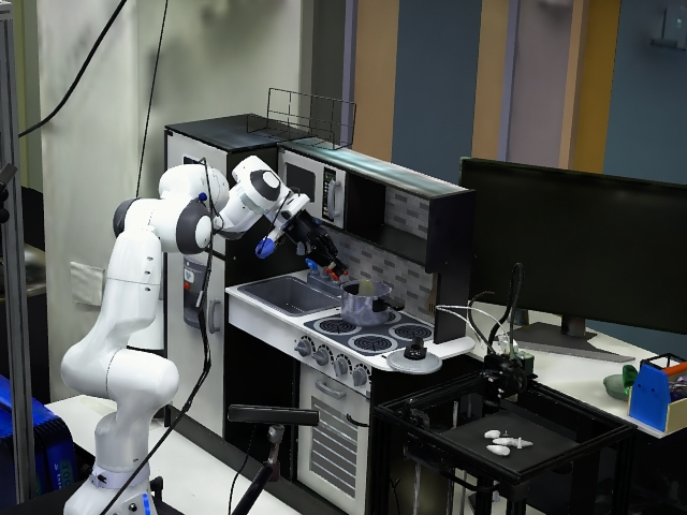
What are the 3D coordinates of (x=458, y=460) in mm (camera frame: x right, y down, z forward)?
(253, 446, 3122)

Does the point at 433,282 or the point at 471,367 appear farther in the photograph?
the point at 471,367

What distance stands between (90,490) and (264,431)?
102.0 cm

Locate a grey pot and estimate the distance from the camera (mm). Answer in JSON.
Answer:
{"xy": [367, 300], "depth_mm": 3454}

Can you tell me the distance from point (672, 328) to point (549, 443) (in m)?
0.54

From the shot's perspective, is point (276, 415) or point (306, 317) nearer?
point (276, 415)

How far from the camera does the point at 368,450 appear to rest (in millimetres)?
3366

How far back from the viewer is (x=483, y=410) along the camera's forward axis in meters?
3.41

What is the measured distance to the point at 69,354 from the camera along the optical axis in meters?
2.92

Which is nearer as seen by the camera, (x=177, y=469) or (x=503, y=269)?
(x=503, y=269)

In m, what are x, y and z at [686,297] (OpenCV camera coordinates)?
(0.823, 0.097, 3.418)

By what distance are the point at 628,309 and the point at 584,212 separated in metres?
0.27

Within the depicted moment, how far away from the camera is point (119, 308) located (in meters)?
2.88

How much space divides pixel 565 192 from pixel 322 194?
60.7cm

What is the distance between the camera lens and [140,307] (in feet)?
9.45

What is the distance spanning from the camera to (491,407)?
11.173 ft

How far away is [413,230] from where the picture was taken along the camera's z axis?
3521mm

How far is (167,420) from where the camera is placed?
13.451ft
